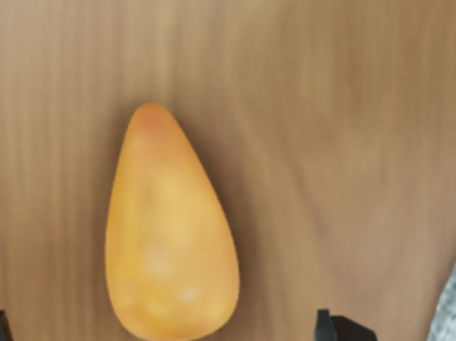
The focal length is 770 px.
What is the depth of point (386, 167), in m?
0.199
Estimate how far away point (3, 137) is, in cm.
19.7
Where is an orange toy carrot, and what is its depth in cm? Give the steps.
Location: (160, 188)
Opposite edges: (107, 222), (228, 222)
Size in pixels = 228 - 107 = 121 px
Physical size ≈ 2.8 cm
Distance from the camera = focal length · physical size / size in pixels = 770 · 2.8 / 121 = 17.8 cm
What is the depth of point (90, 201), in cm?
20.0
